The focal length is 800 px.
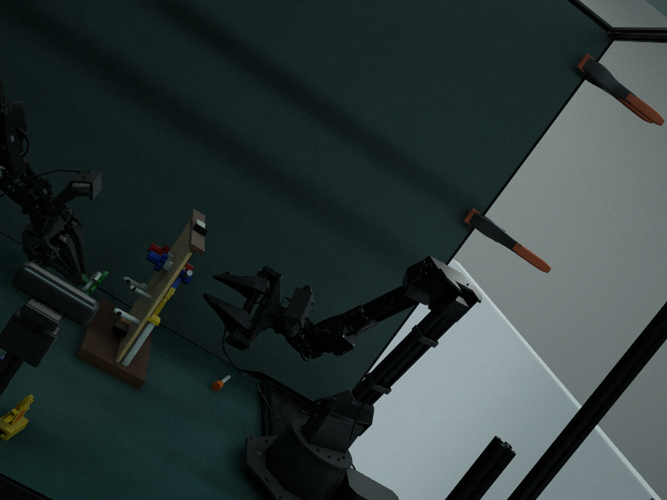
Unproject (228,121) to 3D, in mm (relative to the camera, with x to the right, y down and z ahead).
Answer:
(-208, -255, 1583)

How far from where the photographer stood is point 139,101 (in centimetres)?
155.7

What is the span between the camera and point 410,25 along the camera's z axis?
1.56 metres

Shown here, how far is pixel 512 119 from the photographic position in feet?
5.35

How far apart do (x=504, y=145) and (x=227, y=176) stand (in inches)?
22.46

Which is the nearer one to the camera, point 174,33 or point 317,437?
point 317,437

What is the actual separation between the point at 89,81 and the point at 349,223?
0.58m

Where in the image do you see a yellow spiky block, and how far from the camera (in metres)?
(18, 423), 1.050 metres

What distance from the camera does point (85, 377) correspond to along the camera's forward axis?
1289mm

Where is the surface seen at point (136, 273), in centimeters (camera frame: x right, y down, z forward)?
(-40.5, 4.9, 164.0)

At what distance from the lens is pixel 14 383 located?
1151 millimetres

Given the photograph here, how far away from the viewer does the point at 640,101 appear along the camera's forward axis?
1625 millimetres

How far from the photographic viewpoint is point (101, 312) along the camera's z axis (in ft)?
4.87

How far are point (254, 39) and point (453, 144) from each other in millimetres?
450

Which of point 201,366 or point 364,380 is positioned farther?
point 201,366

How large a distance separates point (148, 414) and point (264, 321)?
0.25 metres

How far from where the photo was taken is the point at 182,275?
1.40 m

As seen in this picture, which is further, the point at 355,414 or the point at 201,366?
the point at 201,366
